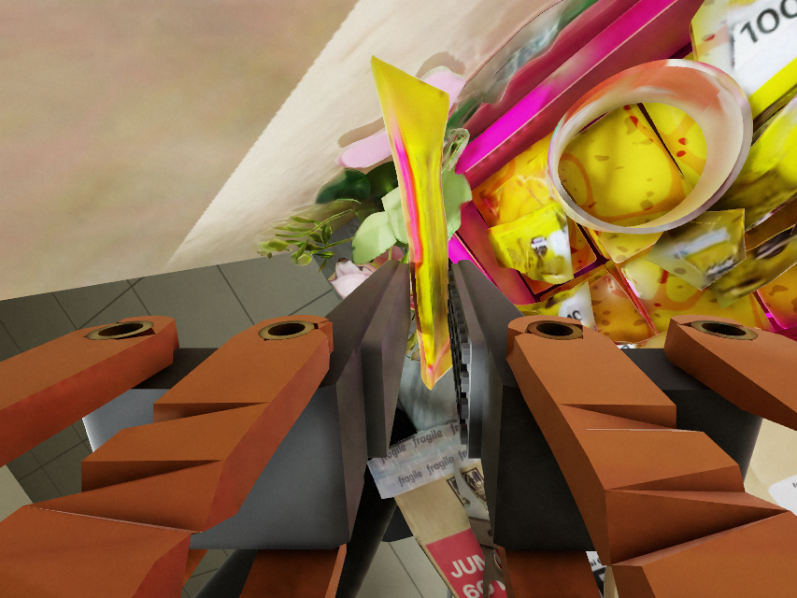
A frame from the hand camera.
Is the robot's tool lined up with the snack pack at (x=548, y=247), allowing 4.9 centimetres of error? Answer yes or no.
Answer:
no
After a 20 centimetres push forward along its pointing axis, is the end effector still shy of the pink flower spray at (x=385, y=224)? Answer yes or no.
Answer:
no
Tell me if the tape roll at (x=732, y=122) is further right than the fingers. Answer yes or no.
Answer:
yes
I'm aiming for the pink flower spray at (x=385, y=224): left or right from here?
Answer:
left
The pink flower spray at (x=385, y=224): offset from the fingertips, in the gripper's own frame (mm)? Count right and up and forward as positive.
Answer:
-24, 15, 84
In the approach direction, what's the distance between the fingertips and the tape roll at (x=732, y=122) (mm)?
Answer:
69
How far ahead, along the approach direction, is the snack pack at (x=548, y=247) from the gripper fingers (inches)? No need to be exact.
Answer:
5
